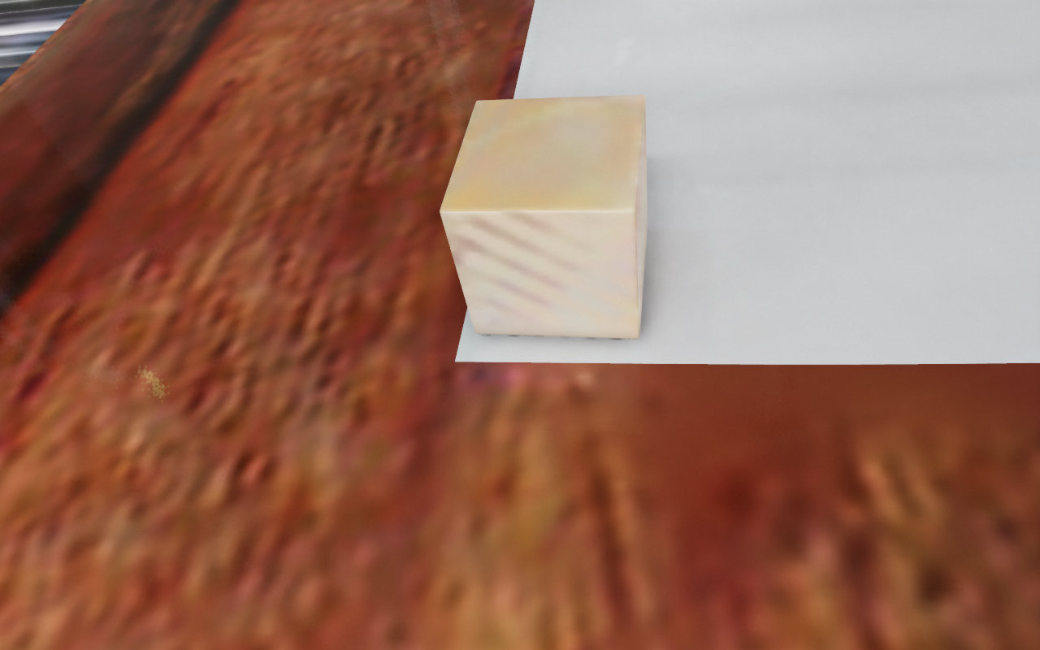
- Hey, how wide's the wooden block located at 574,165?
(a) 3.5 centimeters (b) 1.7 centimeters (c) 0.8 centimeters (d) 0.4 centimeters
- (a) 3.5 centimeters
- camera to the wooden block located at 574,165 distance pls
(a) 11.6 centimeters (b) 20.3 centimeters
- (a) 11.6 centimeters
